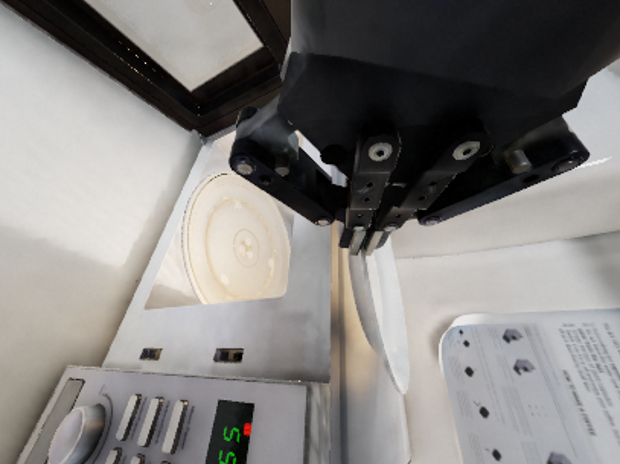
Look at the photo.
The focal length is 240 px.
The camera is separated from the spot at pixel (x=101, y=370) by 18.5 cm.
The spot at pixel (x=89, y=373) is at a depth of 19.0 cm.
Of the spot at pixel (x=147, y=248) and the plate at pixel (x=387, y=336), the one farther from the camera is the spot at pixel (x=147, y=248).
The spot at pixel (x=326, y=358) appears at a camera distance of 14.3 cm.
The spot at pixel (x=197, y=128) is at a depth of 38.3 cm.
